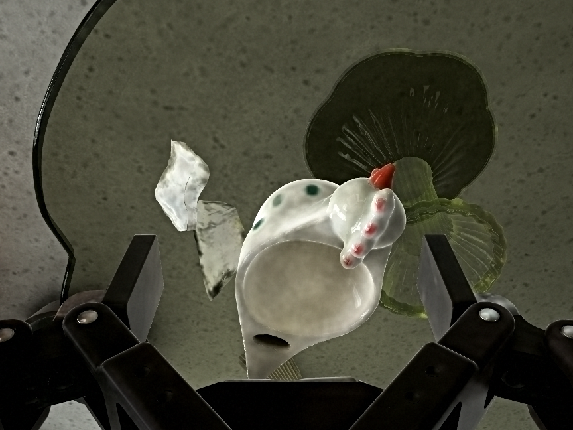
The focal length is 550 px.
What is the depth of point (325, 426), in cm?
11.2
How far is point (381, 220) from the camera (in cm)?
14.9
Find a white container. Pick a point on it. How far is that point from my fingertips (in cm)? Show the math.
Where the fingertips would meet: at (287, 238), depth ≈ 19.5 cm
White container: at (318, 231), depth ≈ 16.4 cm
Ahead = object depth - fingertip depth = 16.4 - 19.5 = -3.1 cm
Right of the fingertips ≈ 1.0 cm
Down from the fingertips ≈ -0.4 cm
Total distance = √(ahead² + right² + down²) = √((-3.1)² + 1.0² + (-0.4)²) = 3.3 cm
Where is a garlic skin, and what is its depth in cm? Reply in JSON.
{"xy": [217, 223], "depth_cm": 20.3}
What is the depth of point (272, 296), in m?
0.197
